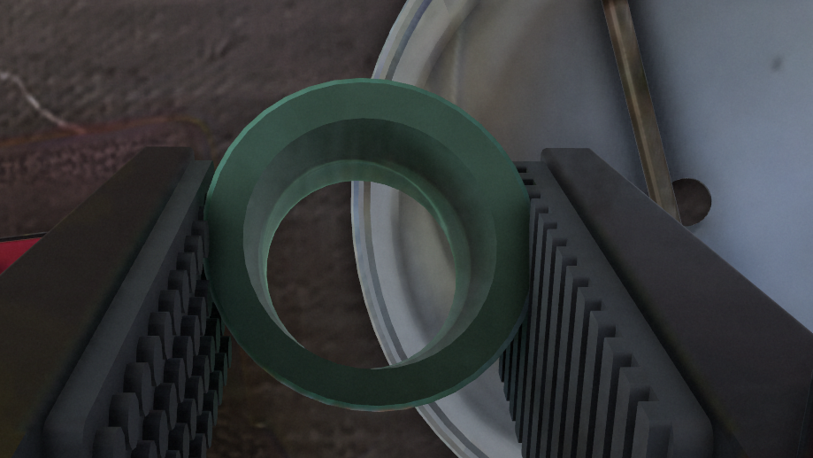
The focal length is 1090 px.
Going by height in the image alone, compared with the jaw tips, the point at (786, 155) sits higher.
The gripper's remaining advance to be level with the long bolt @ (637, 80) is 6.0 cm.
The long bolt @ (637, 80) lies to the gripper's right.
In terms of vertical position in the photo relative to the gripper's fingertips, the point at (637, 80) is further up.
